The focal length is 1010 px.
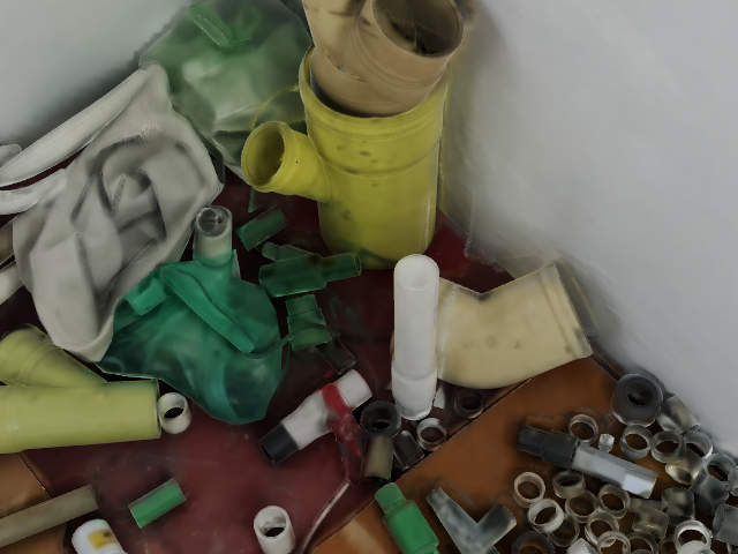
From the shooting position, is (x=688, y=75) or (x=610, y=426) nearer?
(x=688, y=75)

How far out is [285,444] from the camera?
816 millimetres

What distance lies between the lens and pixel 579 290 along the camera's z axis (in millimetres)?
850

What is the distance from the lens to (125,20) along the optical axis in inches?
38.93

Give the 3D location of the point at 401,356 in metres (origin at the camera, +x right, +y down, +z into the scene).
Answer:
(0.025, 0.060, 0.772)

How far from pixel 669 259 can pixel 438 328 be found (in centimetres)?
19.3

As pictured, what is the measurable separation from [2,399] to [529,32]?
494mm

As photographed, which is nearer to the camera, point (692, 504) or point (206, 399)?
point (692, 504)

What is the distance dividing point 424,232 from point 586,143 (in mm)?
231

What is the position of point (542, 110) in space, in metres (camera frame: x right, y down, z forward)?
(0.129, -0.124, 0.751)

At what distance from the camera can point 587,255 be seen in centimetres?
81.0

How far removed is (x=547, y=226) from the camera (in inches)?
32.93

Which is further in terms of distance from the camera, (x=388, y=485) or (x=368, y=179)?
(x=368, y=179)

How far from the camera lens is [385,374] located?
87.9 centimetres

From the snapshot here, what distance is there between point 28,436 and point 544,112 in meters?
0.475

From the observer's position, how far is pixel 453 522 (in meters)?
0.763

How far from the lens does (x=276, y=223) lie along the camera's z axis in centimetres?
93.8
